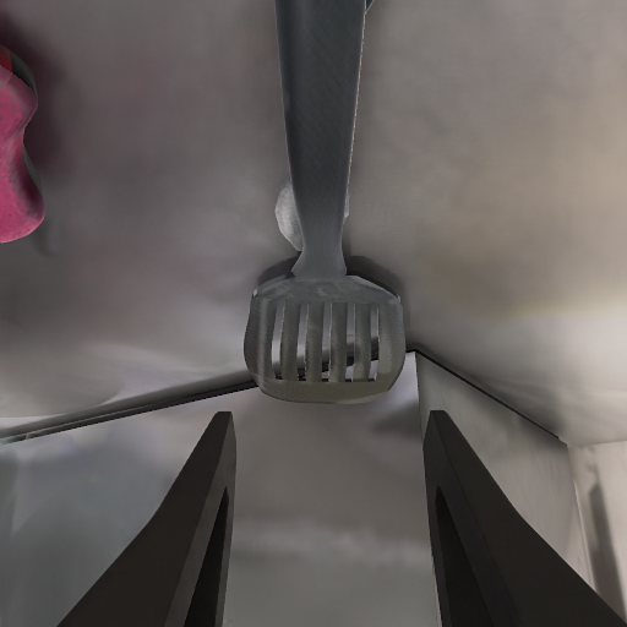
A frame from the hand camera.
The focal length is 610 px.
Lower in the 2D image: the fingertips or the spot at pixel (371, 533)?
The spot at pixel (371, 533)
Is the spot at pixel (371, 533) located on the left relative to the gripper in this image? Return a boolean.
False
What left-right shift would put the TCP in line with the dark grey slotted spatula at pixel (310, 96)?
0.4 cm to the left
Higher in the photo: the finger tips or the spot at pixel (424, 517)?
The finger tips
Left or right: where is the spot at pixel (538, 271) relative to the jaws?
Right
